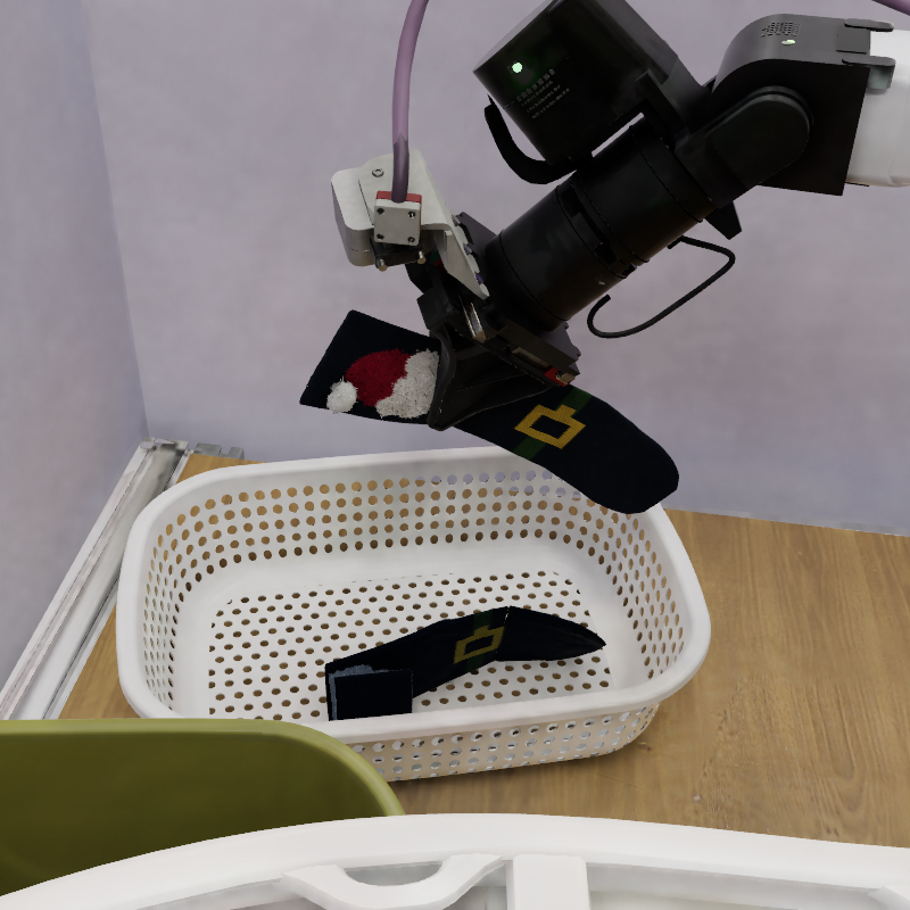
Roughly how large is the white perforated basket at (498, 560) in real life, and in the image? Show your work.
True size ≈ 36.1 cm
Edge pixels: (116, 638), (701, 591)
Size in the image = √((701 − 116)² + (638 − 591)²) = 587 px
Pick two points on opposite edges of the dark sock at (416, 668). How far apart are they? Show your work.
True size ≈ 15.8 cm
Edge pixels: (326, 699), (565, 619)
Size in the image = √((565 − 326)² + (699 − 619)²) = 252 px
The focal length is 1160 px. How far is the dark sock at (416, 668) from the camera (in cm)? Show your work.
Depth = focal length × true size ÷ size in the image = 1160 × 15.8 ÷ 252 = 72.7 cm
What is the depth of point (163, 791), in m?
0.556
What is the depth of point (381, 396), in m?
0.640
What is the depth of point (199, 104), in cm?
82.8
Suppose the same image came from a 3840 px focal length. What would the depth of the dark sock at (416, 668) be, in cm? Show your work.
Depth = focal length × true size ÷ size in the image = 3840 × 15.8 ÷ 252 = 240.8 cm
